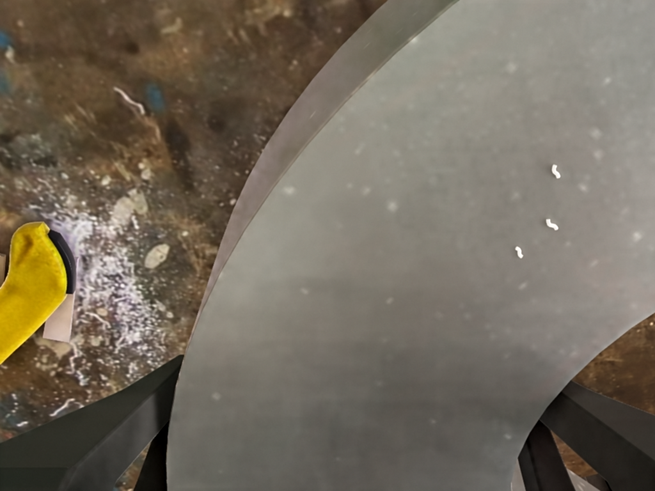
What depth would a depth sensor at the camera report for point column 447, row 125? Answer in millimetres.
120 mm
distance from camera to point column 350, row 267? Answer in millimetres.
131 mm
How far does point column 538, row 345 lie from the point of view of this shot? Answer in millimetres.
138 mm
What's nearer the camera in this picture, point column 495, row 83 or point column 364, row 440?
point column 495, row 83
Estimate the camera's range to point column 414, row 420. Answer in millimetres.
146 mm
